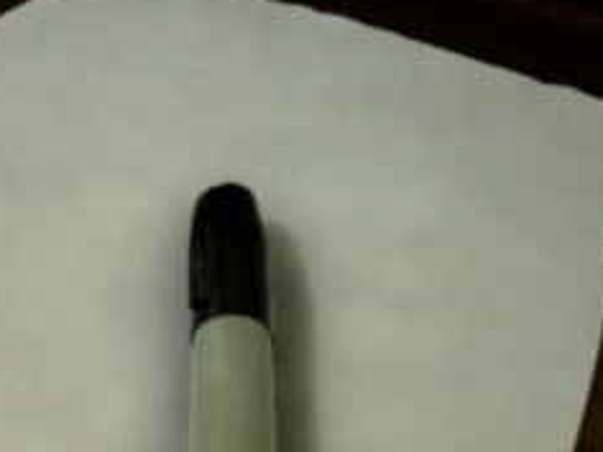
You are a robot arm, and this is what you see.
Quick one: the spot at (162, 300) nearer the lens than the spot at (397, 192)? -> Yes.
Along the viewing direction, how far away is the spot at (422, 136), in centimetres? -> 22.4
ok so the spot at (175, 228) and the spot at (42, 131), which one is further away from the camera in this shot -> spot at (42, 131)
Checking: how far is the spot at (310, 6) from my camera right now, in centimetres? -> 32.7
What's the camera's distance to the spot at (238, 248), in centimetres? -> 14.5
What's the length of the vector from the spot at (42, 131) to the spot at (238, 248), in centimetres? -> 10.4
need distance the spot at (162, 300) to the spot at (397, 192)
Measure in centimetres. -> 7.7
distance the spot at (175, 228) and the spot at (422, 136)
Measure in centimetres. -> 9.3
